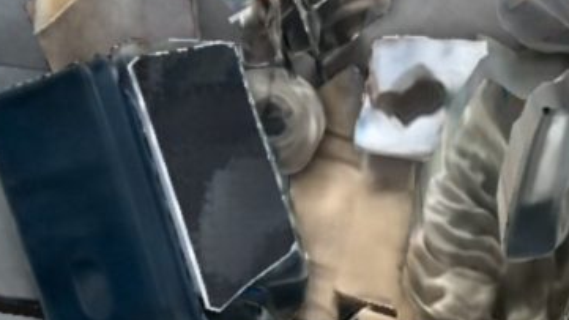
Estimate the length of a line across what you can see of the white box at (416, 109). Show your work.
Real size ≈ 7.7 cm
Endpoints: (407, 159), (431, 38)
Size in pixels = √((431 - 407)² + (159 - 38)²) = 123 px
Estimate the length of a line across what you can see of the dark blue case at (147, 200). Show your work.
Real size ≈ 16.6 cm
Endpoints: (19, 243), (274, 158)
Size in pixels = √((274 - 19)² + (243 - 158)²) = 269 px
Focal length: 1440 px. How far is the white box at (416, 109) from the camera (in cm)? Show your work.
Depth = focal length × real size / size in pixels = 1440 × 7.7 / 123 = 90.1 cm
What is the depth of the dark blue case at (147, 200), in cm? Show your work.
Depth = focal length × real size / size in pixels = 1440 × 16.6 / 269 = 88.9 cm
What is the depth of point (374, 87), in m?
0.888
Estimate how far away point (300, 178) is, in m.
0.909
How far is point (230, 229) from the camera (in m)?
0.863
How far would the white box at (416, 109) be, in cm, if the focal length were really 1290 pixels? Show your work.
Depth = focal length × real size / size in pixels = 1290 × 7.7 / 123 = 80.8 cm
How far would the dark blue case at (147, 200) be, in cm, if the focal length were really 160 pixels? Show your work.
Depth = focal length × real size / size in pixels = 160 × 16.6 / 269 = 9.9 cm
